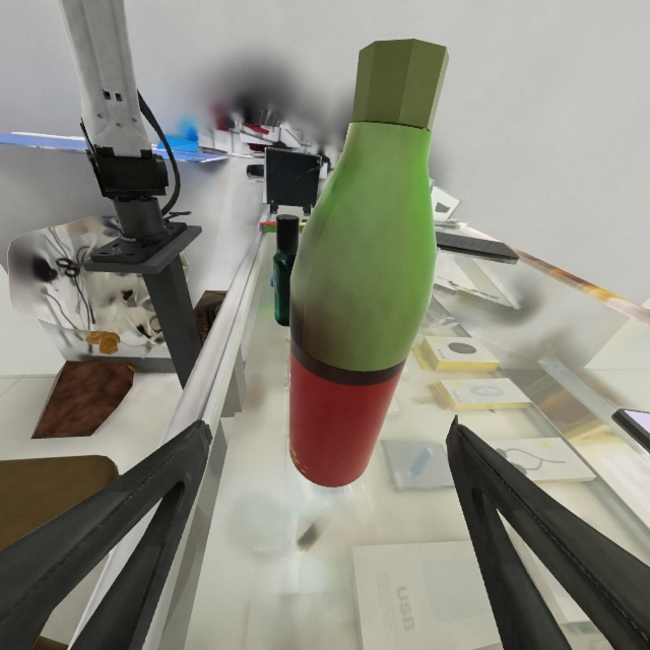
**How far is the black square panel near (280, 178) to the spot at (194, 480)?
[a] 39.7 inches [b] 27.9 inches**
[b] 27.9 inches

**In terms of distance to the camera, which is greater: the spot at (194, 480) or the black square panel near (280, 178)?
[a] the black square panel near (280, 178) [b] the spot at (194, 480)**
[a] the black square panel near (280, 178)

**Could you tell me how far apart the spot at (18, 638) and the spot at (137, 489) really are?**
1.0 inches.

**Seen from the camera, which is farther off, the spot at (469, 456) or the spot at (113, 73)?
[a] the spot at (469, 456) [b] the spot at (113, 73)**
[b] the spot at (113, 73)

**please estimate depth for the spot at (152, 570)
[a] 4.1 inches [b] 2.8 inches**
[b] 2.8 inches

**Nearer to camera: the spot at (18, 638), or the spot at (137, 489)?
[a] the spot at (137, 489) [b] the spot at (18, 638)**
[b] the spot at (18, 638)

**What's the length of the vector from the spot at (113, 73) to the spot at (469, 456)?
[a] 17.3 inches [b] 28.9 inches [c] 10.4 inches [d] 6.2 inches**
[a] 17.3 inches

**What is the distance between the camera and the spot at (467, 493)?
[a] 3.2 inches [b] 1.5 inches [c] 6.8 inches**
[a] 3.2 inches

